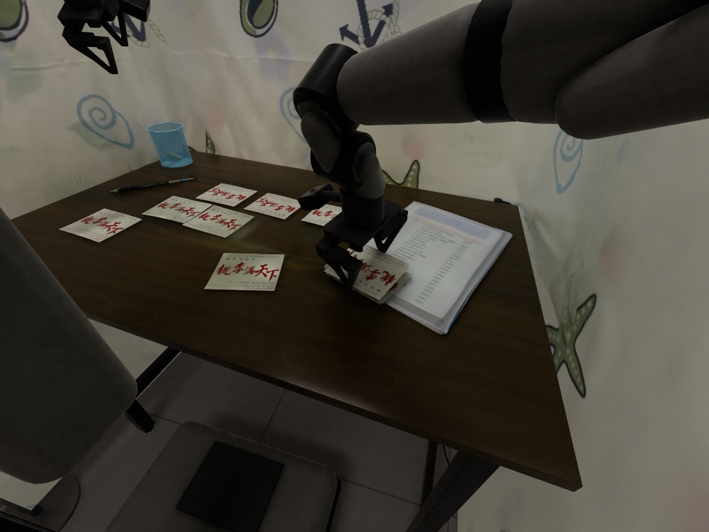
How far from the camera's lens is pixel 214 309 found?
17.10 inches

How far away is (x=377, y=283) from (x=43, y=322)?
353mm

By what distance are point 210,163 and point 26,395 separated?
792 millimetres

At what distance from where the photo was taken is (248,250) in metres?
0.548

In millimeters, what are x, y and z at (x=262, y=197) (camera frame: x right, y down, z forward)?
(-216, -161, 707)

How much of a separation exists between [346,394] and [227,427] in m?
0.880

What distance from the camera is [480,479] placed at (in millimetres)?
415

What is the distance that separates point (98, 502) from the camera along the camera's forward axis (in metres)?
0.840

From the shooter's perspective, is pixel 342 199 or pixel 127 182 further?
pixel 127 182

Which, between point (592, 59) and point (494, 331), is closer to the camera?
point (592, 59)

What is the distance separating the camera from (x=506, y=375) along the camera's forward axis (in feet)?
1.207

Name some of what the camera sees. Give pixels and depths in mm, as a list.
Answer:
- white document [425, 239]: 587 mm
- white greeting card [246, 274]: 491 mm
- blue pencil cup [167, 143]: 787 mm

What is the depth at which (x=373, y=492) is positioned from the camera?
882 mm

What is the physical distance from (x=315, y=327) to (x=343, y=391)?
0.101 meters

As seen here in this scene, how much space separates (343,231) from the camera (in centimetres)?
39.2

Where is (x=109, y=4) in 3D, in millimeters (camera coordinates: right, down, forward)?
(-465, -496, 569)

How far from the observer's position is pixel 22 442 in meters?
0.202

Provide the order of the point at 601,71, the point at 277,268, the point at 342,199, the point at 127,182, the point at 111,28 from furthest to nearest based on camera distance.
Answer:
the point at 127,182
the point at 111,28
the point at 277,268
the point at 342,199
the point at 601,71
